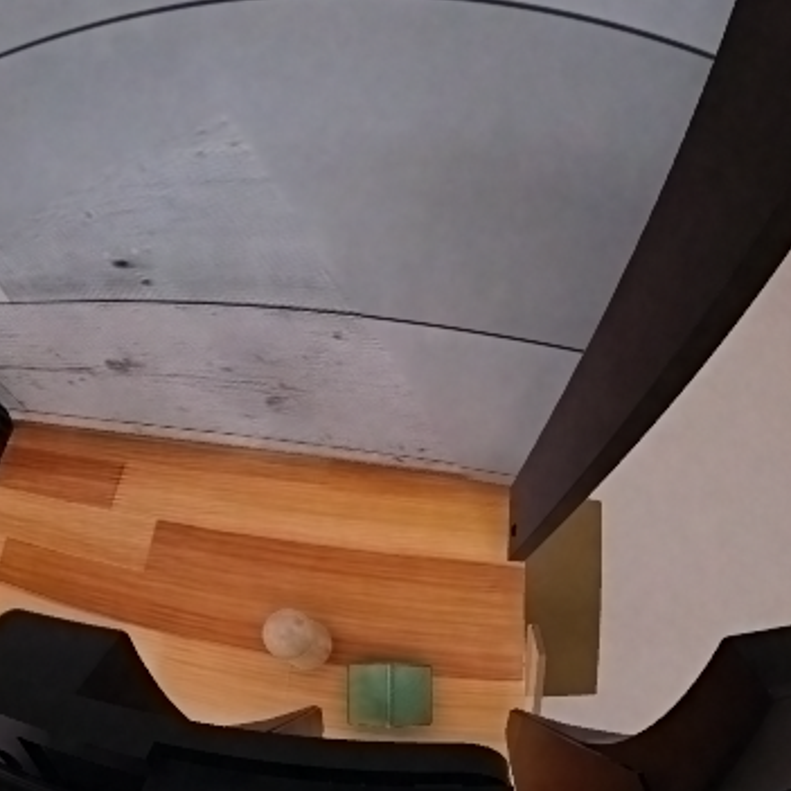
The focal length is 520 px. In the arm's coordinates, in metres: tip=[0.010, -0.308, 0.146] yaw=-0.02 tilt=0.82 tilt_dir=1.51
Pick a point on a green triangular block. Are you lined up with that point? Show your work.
Green triangular block: pixel (397, 686)
Spot straight below the gripper: (406, 709)
Error right in the picture ≈ -0.004 m
Error up in the picture ≈ 0.011 m
Picture right, in the arm's axes = (cos(yaw), sin(yaw)) = (cos(-0.02), sin(-0.02)) = (1.000, -0.020)
Picture up, in the arm's axes = (-sin(yaw), cos(yaw)) = (0.020, 1.000)
Move = error right · picture right + error up · picture up = -0.004 · (1.000, -0.020) + 0.011 · (0.020, 1.000) = (-0.004, 0.011) m
New position = tip + move = (0.010, -0.308) + (-0.004, 0.011) = (0.006, -0.297) m
Length of the move = √((-0.004)² + 0.011²) = 0.012 m
Lined up (within 0.02 m)? 0.012 < 0.02, so yes
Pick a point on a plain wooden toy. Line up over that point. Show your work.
Plain wooden toy: pixel (282, 627)
Spot straight below the gripper: (406, 709)
Error right in the picture ≈ -0.049 m
Error up in the picture ≈ 0.031 m
Picture right, in the arm's axes = (cos(yaw), sin(yaw)) = (cos(-0.02), sin(-0.02)) = (1.000, -0.020)
Picture up, in the arm's axes = (-sin(yaw), cos(yaw)) = (0.020, 1.000)
Move = error right · picture right + error up · picture up = -0.049 · (1.000, -0.020) + 0.031 · (0.020, 1.000) = (-0.048, 0.032) m
New position = tip + move = (0.010, -0.308) + (-0.048, 0.032) = (-0.038, -0.276) m
Length of the move = √((-0.048)² + 0.032²) = 0.058 m
Lined up before the move (within 0.02 m)? 0.058 ≥ 0.02, so no
